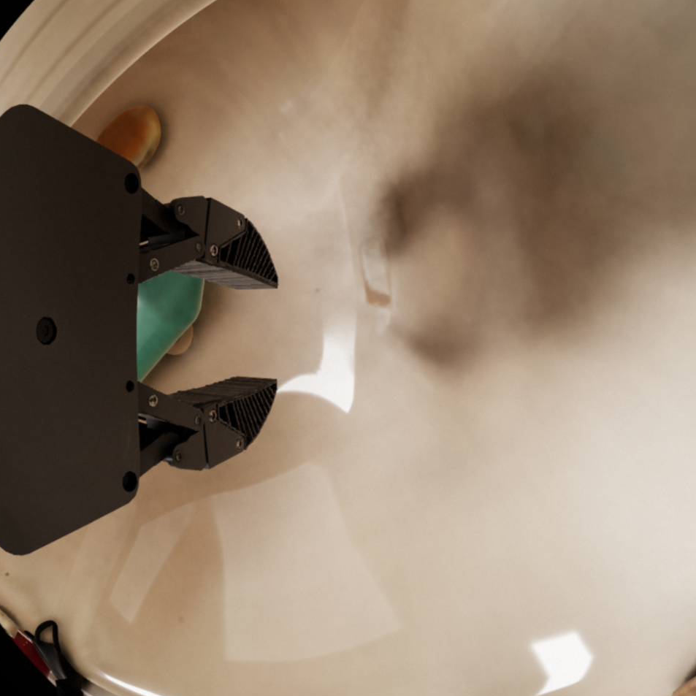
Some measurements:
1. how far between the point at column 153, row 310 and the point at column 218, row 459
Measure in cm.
14.2 centimetres
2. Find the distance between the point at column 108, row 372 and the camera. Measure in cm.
6.8 centimetres
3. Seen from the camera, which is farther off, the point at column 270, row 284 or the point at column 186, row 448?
the point at column 270, row 284
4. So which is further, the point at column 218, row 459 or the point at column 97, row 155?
the point at column 218, row 459
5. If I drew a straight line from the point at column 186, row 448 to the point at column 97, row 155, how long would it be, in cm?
9.4 centimetres
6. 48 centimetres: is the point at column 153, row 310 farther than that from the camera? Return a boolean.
false
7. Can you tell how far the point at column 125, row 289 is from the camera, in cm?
7.3 centimetres
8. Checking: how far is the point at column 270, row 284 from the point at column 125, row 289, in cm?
11.2 centimetres
